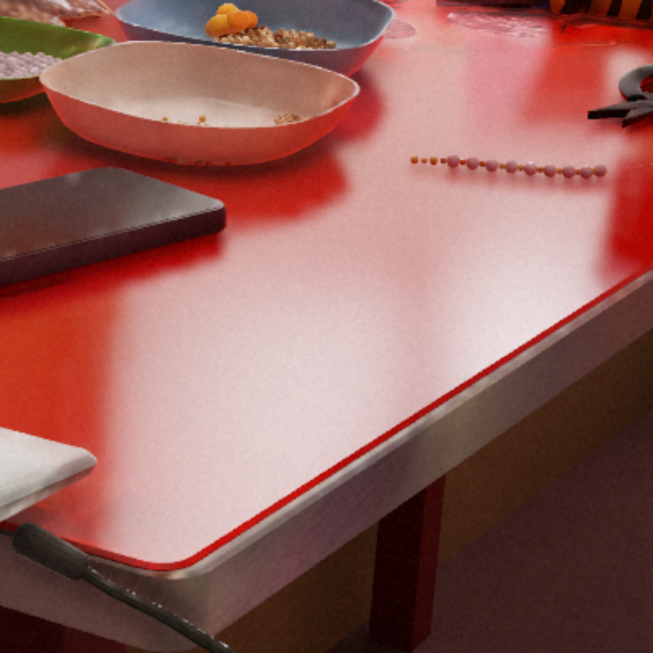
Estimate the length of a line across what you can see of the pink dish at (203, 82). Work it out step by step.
Physical size ≈ 13.4 cm
Opposite edges: (44, 87), (339, 120)
Size in the image = √((339 − 44)² + (120 − 87)²) = 297 px
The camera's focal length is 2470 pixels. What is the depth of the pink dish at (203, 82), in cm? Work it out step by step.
Depth = focal length × physical size ÷ size in the image = 2470 × 13.4 ÷ 297 = 111.4 cm
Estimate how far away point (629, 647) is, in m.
2.284
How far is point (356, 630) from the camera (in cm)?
229.1
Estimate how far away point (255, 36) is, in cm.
129.0
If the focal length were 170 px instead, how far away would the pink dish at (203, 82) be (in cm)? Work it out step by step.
Depth = focal length × physical size ÷ size in the image = 170 × 13.4 ÷ 297 = 7.7 cm
